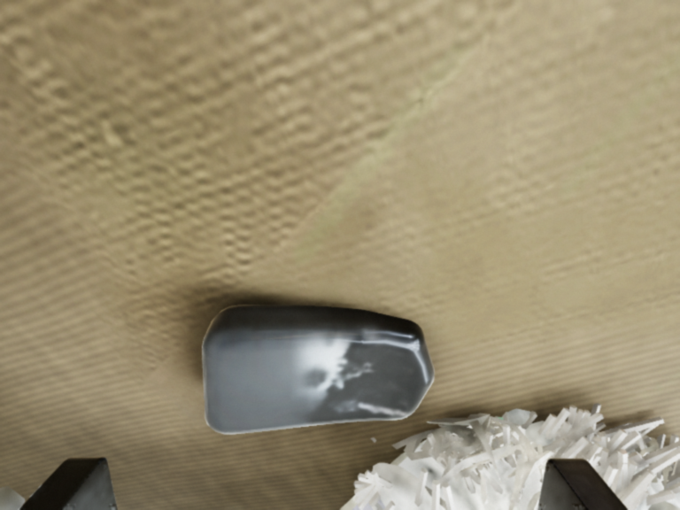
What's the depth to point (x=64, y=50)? Roughly 7.5 cm
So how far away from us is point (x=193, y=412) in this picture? Roughly 14.2 cm
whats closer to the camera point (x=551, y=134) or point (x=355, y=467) Point (x=551, y=134)
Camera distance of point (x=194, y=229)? Roughly 9.6 cm
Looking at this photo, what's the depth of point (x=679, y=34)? Roughly 7.0 cm
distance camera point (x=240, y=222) Roughly 9.4 cm
